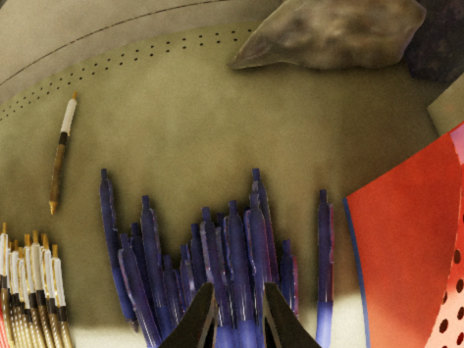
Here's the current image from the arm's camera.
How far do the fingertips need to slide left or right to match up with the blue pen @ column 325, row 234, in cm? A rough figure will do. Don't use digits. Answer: right six centimetres
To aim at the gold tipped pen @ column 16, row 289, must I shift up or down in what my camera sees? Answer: down
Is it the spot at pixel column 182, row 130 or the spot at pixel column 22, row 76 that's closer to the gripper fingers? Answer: the spot at pixel column 182, row 130
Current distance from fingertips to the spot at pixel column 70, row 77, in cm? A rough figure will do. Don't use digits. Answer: thirty-two centimetres
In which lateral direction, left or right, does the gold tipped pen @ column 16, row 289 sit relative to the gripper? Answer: left
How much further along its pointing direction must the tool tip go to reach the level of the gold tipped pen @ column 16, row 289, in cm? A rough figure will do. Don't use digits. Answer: two centimetres
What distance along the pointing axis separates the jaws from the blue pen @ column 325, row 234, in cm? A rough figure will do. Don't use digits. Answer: seven centimetres
